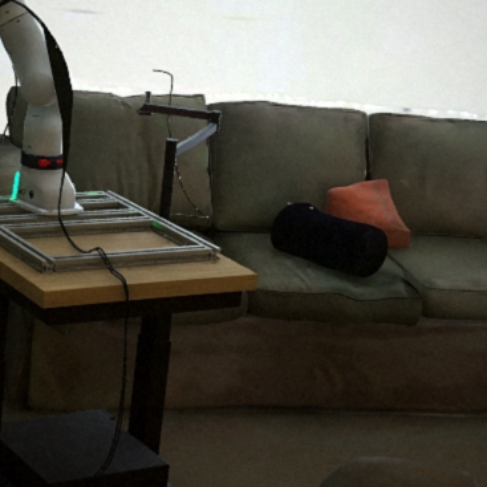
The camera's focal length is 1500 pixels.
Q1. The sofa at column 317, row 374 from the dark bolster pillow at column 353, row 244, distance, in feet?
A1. 1.5ft.

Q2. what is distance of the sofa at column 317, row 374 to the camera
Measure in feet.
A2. 16.4ft.

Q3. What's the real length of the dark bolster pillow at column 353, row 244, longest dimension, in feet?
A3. 1.3ft.

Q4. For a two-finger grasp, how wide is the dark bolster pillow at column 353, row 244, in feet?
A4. 0.6ft.

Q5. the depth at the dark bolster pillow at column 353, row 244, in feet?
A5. 16.4ft.

